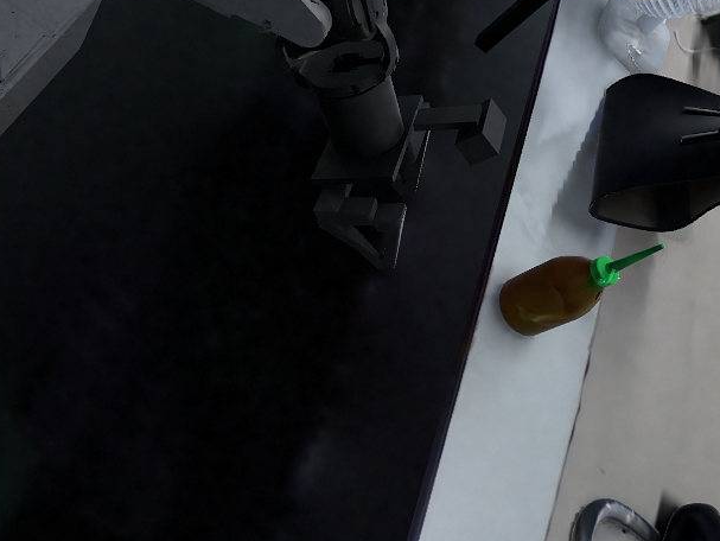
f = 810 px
Query: What depth does the camera see the black handbag at pixel (x=652, y=183) at? Answer in cm. A rough figure will do. Answer in JSON.
Result: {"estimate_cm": 81}
Query: What is the depth value of the brown glue bottle at pixel (x=527, y=294)? Answer in cm. A rough figure will do. Answer in JSON.
Result: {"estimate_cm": 76}
Query: In terms of depth, which comes first from the camera: the point at (x=582, y=524) or the point at (x=50, y=53)? Answer in JSON.
Result: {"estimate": "point at (x=582, y=524)"}
Query: distance the black handbag at pixel (x=652, y=183) and the brown glue bottle at pixel (x=527, y=294)
Answer in cm. A rough figure will do. Answer in JSON.
Result: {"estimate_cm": 18}
Query: Is the camera closer to the point at (x=622, y=362) than to the point at (x=400, y=122)? Answer in JSON.
Result: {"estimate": false}
Query: Which is further into the scene, the point at (x=612, y=217) or the point at (x=295, y=72)? Answer in JSON.
Result: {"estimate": "point at (x=612, y=217)"}
Query: For this image, determine the depth of the point at (x=517, y=323). Answer in cm. A rough figure will do. Answer in JSON.
Result: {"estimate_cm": 79}
Query: Q: distance between the point at (x=295, y=72) and the point at (x=400, y=122)? Answer in cm. A rough figure will do. Answer in JSON.
Result: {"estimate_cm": 9}
